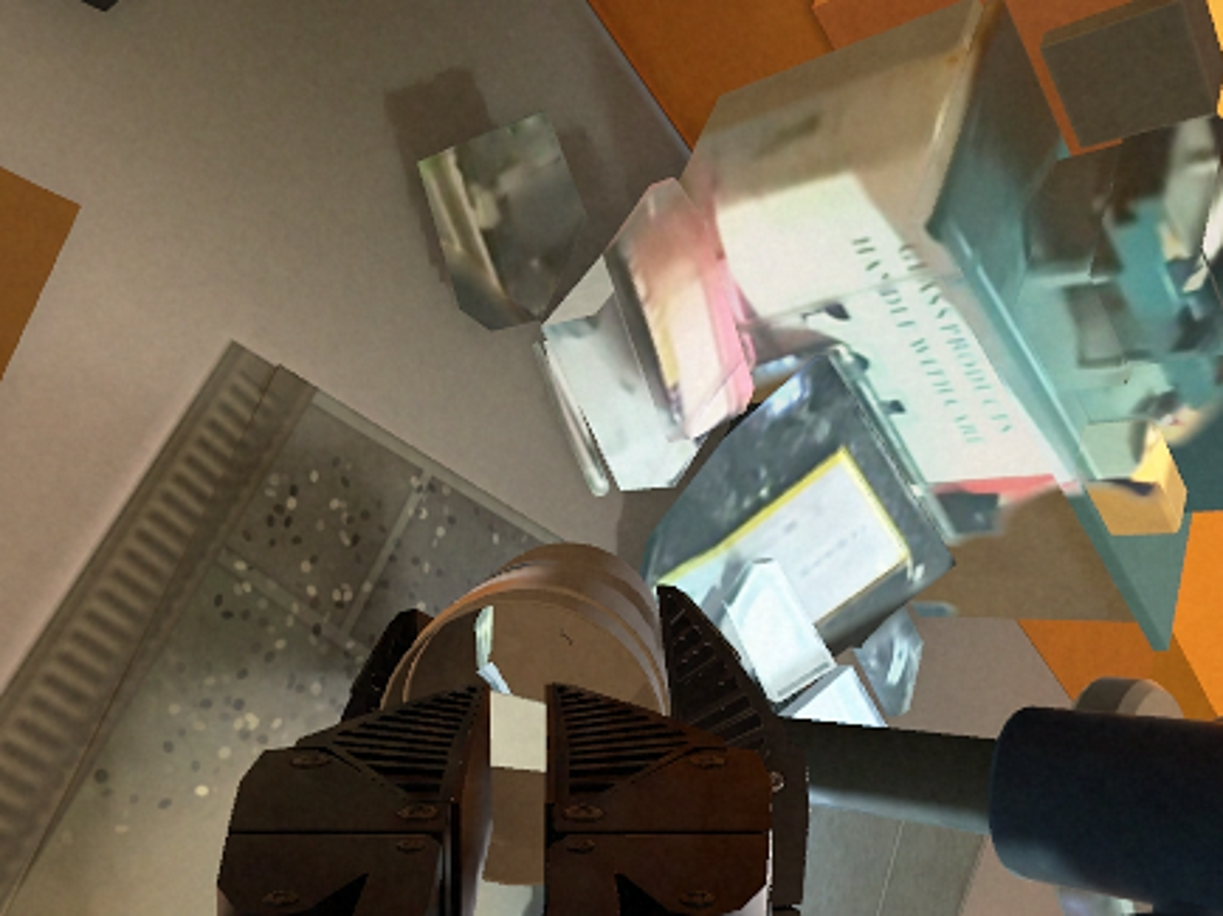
What's the real length of the pink rectangular block at (691, 339), longest dimension? -> roughly 8.8cm
What's the minimum gripper opening that fits around the shiny gray block at (508, 178)? -> roughly 5.3cm
Let me check the distance from the shiny gray block at (508, 178) to the pink rectangular block at (691, 339). -> roughly 9.3cm
